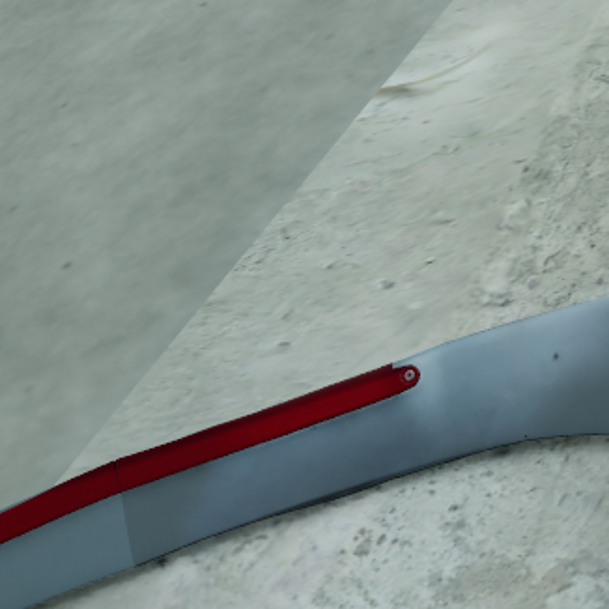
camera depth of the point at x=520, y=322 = 5 ft
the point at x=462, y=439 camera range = 5 ft
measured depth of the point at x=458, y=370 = 5 ft
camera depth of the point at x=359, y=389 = 5 ft
